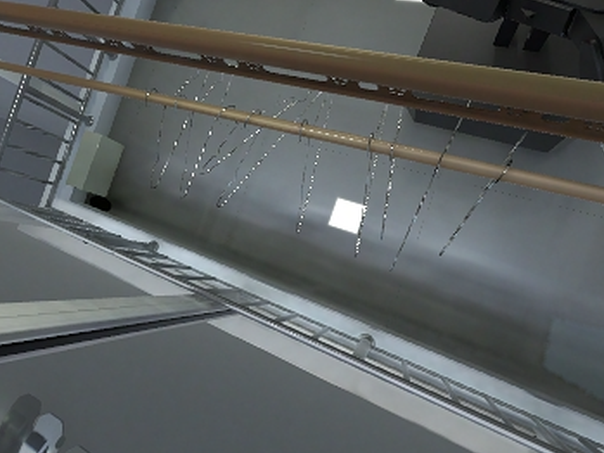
For the overhead drying rack bar at (x=494, y=89) versus the tan hanging rod at (x=310, y=132), closer to the camera is the overhead drying rack bar.
The direct distance between the tan hanging rod at (x=310, y=132) and the overhead drying rack bar at (x=494, y=89) works out to 39 centimetres.
The real-world distance between the point at (x=362, y=70) and the point at (x=324, y=135) is approximately 30 centimetres.
Of the point at (x=599, y=19) and the point at (x=388, y=95), the one with the larger depth is the point at (x=599, y=19).
The point at (x=585, y=47) and the point at (x=475, y=61) are 94 centimetres apart.
